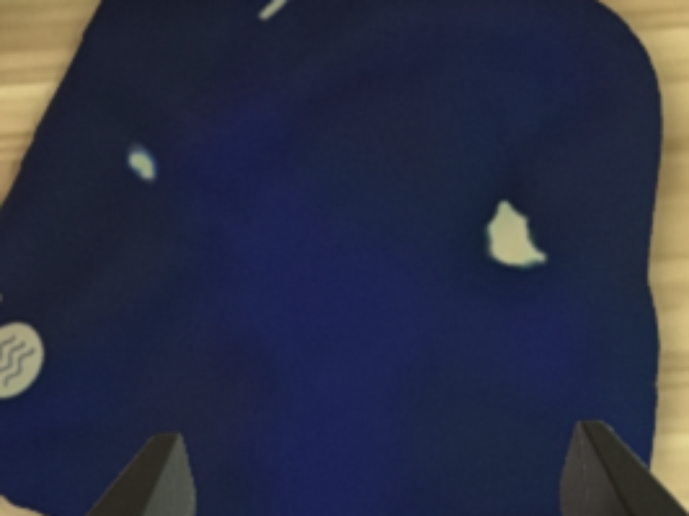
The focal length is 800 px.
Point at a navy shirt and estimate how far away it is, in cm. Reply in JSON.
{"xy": [176, 236], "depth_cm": 31.8}
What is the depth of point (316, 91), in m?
0.33
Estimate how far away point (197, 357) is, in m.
0.31
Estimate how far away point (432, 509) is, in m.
0.29
